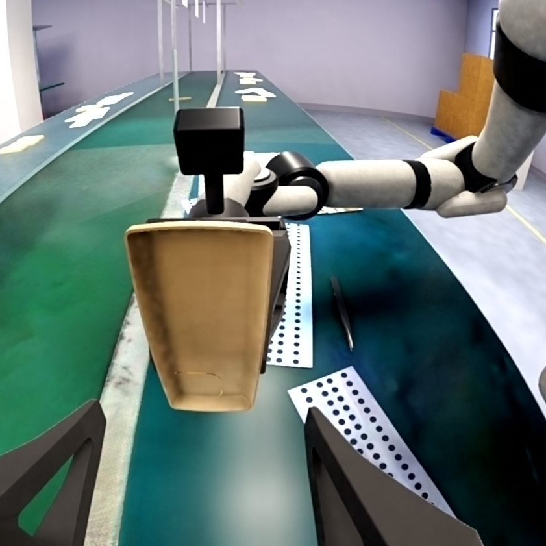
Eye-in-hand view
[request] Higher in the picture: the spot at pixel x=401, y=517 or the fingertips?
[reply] The fingertips.
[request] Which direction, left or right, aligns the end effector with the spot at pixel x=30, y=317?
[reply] Left.
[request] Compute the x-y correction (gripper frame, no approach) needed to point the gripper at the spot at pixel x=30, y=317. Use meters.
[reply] Left by 0.266 m, down by 0.134 m.
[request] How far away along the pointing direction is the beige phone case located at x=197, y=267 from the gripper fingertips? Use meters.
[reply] 0.043 m.
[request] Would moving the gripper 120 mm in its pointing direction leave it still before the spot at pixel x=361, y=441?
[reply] No.
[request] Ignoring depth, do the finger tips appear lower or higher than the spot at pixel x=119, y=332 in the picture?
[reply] Lower.
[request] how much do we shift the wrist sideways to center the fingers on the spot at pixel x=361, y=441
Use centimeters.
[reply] Right by 12.8 cm.
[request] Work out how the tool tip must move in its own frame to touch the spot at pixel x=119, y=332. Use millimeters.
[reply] Left by 128 mm, down by 136 mm, forward by 226 mm.
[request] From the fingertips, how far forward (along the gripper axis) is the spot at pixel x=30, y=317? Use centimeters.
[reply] 23.5 cm.
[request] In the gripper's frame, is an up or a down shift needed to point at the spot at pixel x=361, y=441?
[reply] Down.
